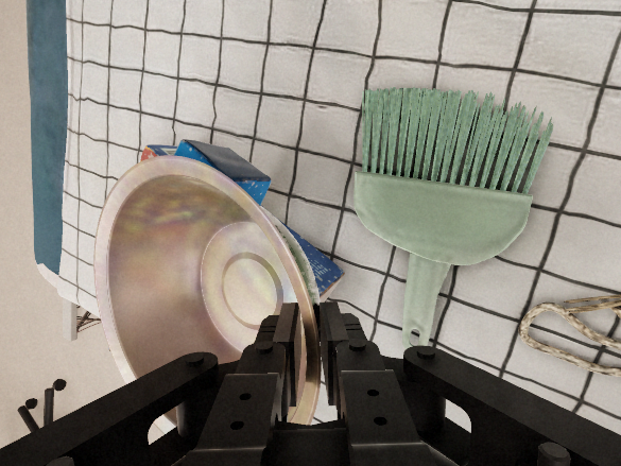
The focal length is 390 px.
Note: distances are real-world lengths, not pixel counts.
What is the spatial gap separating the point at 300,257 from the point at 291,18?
0.778ft

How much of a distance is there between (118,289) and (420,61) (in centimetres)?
23.4

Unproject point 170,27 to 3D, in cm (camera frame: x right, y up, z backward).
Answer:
(-13.0, 19.1, -37.3)

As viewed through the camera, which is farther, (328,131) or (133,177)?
(328,131)

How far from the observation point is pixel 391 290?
30.5cm

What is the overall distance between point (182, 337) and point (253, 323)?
0.044 meters

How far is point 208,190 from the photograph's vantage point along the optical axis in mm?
177

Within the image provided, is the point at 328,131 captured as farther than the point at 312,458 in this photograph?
Yes

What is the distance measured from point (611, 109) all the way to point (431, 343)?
0.617 ft

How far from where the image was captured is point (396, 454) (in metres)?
0.060

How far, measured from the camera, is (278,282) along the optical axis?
0.189 m

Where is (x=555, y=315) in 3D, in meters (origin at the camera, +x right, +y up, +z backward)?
(0.160, -0.054, -0.252)

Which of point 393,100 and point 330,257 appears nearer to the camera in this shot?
point 393,100

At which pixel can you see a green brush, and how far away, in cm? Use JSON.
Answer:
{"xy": [443, 208], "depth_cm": 26.3}

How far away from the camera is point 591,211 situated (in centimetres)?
23.3

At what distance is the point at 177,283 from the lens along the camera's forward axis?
21.6cm

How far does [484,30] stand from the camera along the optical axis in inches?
9.51

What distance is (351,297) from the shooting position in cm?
32.2
